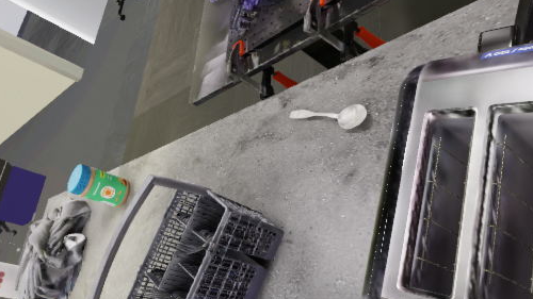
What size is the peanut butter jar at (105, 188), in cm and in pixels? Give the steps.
Real size ≈ 10.3 cm
Opposite edges: (88, 182), (127, 196)
Size in the image = √((127 − 88)² + (196 − 182)²) = 41 px
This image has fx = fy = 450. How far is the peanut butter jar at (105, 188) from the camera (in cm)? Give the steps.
Depth = focal length × real size ÷ size in the image = 450 × 10.3 ÷ 41 = 113.0 cm
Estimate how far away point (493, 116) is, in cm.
31.9
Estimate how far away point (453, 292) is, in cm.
29.0
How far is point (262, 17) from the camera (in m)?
0.941
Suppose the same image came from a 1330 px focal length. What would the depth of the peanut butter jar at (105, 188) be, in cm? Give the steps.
Depth = focal length × real size ÷ size in the image = 1330 × 10.3 ÷ 41 = 334.1 cm
